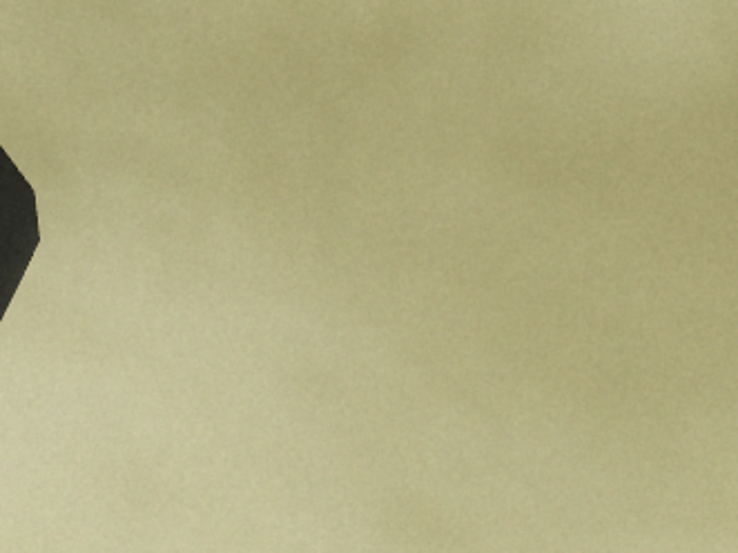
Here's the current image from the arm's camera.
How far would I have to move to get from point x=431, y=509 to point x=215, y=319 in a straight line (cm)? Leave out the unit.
2.9
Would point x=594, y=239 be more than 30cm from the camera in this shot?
no
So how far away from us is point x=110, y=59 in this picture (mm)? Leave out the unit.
181
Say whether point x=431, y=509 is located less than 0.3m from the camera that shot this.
yes
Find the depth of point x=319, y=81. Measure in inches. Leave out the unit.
7.1
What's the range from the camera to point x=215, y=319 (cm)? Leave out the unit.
19.1
